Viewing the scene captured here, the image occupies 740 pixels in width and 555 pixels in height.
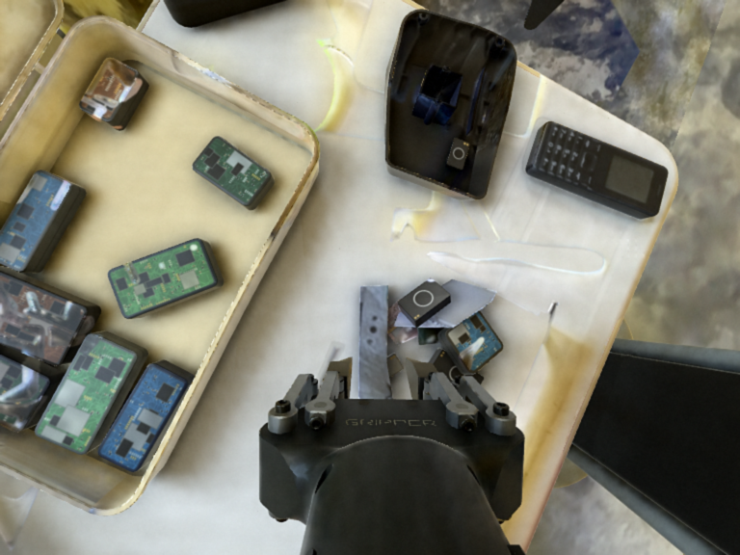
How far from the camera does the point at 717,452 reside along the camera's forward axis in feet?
0.962

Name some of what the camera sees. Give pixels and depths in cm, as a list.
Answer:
- black keypad phone (573, 150): 27.2 cm
- black plastic cover (456, 60): 26.8 cm
- green circuit-board block (91, 407): 22.6 cm

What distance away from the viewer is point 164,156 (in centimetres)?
25.5

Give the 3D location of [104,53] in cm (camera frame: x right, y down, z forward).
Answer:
(-20.4, -17.2, 24.3)

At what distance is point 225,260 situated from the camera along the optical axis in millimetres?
254

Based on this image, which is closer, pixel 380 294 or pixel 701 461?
pixel 380 294

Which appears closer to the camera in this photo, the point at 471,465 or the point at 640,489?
the point at 471,465

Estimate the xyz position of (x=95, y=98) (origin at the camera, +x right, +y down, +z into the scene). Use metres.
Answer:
(-0.206, -0.134, 0.238)

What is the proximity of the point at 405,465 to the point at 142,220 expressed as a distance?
274mm

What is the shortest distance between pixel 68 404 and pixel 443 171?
13.08 inches

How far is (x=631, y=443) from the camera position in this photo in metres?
0.386

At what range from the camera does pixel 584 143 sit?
0.273 meters

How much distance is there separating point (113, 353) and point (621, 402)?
1.876 ft

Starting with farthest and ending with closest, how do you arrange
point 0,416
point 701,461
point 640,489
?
point 640,489 → point 701,461 → point 0,416

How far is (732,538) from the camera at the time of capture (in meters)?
0.258

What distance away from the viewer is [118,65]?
24.1 centimetres

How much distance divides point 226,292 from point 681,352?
1.678 feet

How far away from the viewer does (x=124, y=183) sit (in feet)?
0.824
